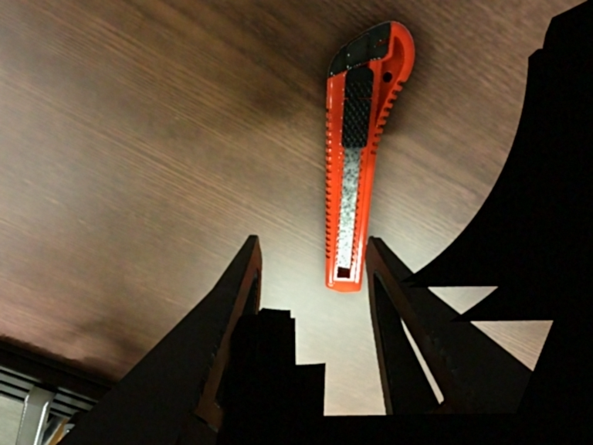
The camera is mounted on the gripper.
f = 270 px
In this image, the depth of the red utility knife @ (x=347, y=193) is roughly fifteen centimetres.
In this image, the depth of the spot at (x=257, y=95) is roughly fourteen centimetres.
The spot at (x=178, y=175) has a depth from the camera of sixteen centimetres.
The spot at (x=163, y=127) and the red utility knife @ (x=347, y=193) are eleven centimetres apart.
